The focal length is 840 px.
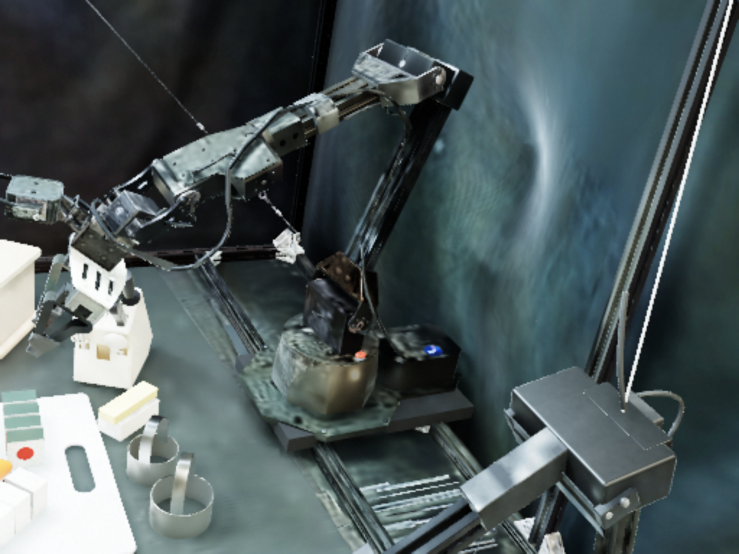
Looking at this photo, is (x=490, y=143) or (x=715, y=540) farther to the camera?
(x=490, y=143)

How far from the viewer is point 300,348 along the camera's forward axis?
1034 millimetres

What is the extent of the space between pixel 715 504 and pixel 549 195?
0.36 metres

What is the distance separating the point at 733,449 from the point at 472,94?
1.804 ft

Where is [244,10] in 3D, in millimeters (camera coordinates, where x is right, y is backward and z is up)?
(-189, -1280, 404)

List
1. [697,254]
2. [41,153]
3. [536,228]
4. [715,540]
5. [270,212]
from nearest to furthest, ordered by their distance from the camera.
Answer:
[697,254]
[715,540]
[536,228]
[41,153]
[270,212]

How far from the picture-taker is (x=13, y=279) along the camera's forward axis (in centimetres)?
110.1

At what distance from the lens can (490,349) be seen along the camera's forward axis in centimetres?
110.9

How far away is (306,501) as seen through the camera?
37.76 inches

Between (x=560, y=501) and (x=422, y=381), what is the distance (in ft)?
0.93

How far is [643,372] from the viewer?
0.83m

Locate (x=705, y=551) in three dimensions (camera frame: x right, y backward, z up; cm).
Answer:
(33.0, -83.0, -27.0)

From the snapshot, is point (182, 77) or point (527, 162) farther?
point (182, 77)

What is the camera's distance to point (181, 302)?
4.279ft

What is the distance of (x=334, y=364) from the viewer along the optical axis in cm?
101.9

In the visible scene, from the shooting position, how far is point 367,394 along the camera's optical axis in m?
1.08

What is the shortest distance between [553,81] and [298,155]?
62.3cm
